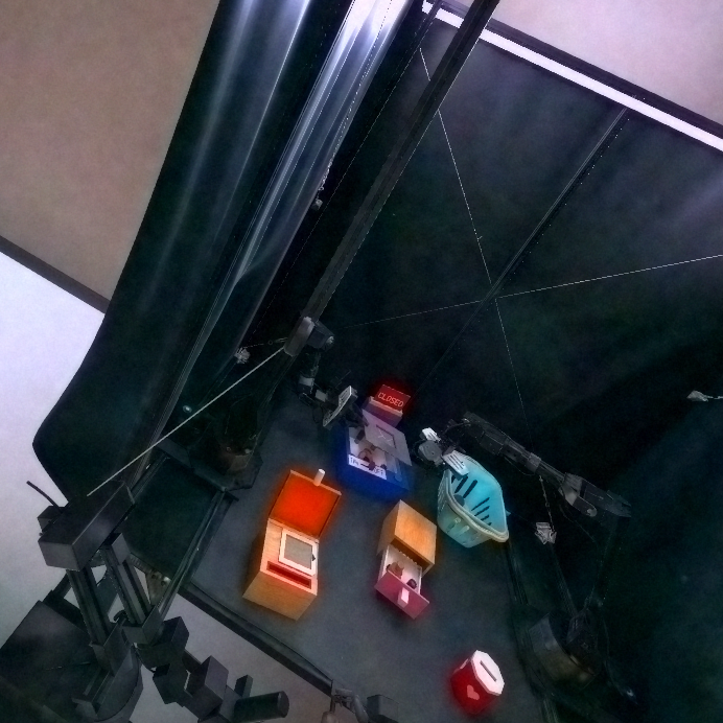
Is the separation between the cabinet seen at <405, 527> and the camera under 3 m? Write 1 for yes and 0 for no.
Answer: 1
Pixel <370, 447>: how much farther than the charity tin seen at <476, 678>?
Answer: approx. 0.44 m
Find the distance between the teal basket seen at <499, 525> and the camera.
Answer: approx. 1.48 m
how far away is the charity tin seen at <476, 678> from the teal basket seen at <499, 525>
Answer: approx. 0.44 m
Between pixel <178, 155> and pixel <546, 329>, how far is it?
Answer: approx. 1.28 m
Range to pixel <263, 715>?
Answer: approx. 0.67 m
Give an estimate of the distance between pixel <263, 715> and the cabinet seen at <405, 527>.
Answer: approx. 0.65 m
